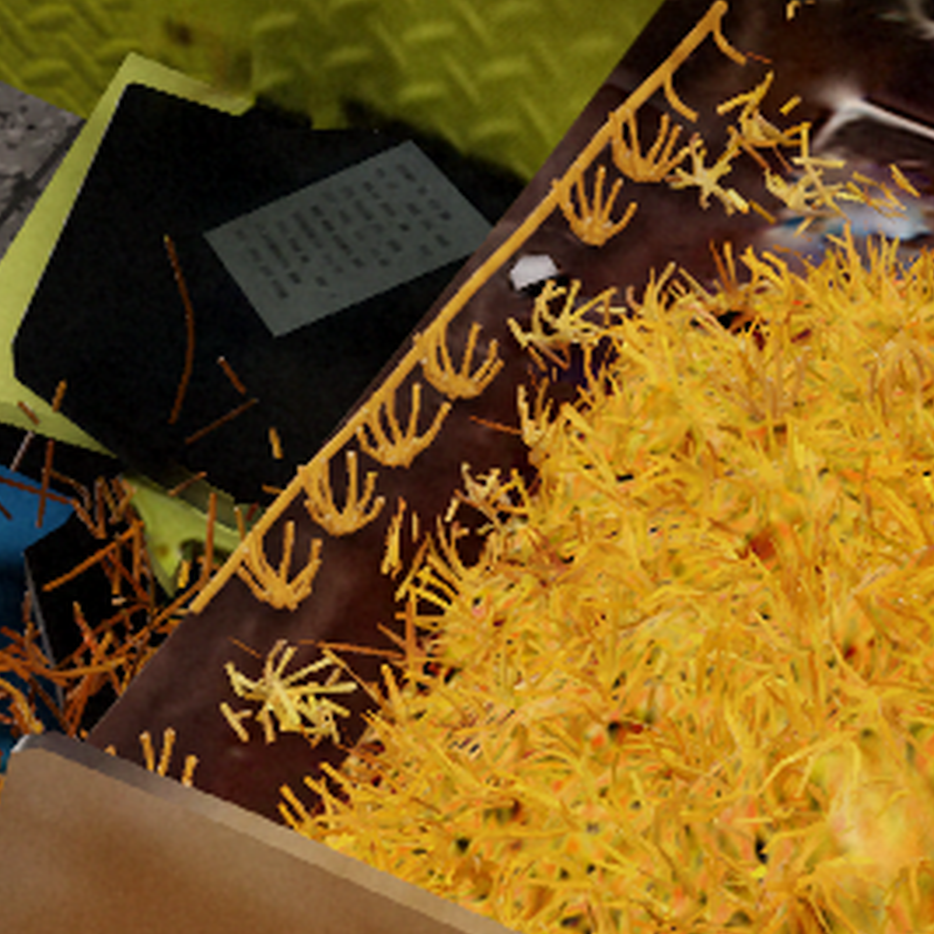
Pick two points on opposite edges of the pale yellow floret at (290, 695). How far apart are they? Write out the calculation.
True size ≈ 2.3 cm
Edge pixels: (259, 711), (339, 671)
Size in the image = √((339 - 259)² + (711 - 671)²) = 89 px
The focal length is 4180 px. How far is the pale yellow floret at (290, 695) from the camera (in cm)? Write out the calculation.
Depth = focal length · true size / size in the image = 4180 · 2.3 / 89 = 108.0 cm
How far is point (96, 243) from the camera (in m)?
1.607
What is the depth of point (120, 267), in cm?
160.0
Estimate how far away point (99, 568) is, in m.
1.544
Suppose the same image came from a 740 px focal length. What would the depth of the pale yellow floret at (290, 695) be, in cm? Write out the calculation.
Depth = focal length · true size / size in the image = 740 · 2.3 / 89 = 19.1 cm
